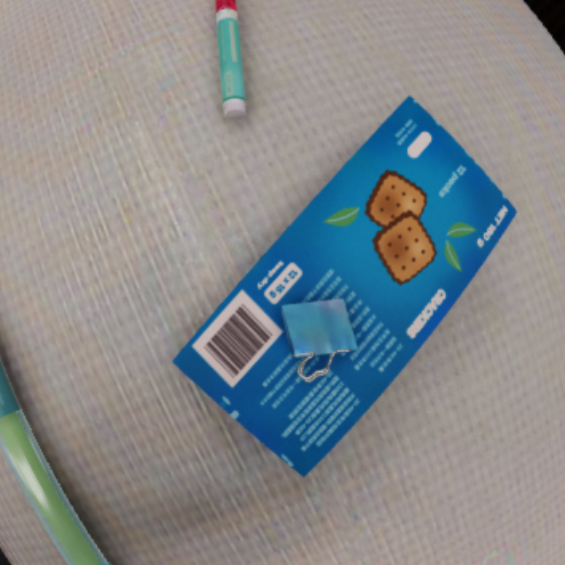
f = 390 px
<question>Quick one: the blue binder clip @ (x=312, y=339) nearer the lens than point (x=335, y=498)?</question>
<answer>yes</answer>
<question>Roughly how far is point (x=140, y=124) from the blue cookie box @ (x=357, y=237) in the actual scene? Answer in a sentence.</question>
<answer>The estimated distance from the blue cookie box @ (x=357, y=237) to point (x=140, y=124) is 18.2 centimetres.</answer>
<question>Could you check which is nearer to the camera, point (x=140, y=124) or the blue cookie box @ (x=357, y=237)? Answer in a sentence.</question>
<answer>Of the blue cookie box @ (x=357, y=237) and point (x=140, y=124), the one nearer the lens is the blue cookie box @ (x=357, y=237).</answer>
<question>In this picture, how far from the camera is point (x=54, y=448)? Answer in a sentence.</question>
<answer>The image puts point (x=54, y=448) at a depth of 23.5 centimetres.</answer>
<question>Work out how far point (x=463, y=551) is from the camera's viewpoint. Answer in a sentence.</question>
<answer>From where the picture was taken, point (x=463, y=551) is about 24.5 centimetres away.</answer>
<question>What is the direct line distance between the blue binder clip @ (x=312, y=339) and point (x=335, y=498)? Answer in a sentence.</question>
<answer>The blue binder clip @ (x=312, y=339) and point (x=335, y=498) sit about 13.7 centimetres from each other.</answer>
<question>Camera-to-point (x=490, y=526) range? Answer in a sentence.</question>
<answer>In camera coordinates, point (x=490, y=526) has a depth of 24.8 centimetres.</answer>
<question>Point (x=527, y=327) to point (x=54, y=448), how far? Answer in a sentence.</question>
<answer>The segment joining point (x=527, y=327) and point (x=54, y=448) has a length of 37.6 centimetres.</answer>
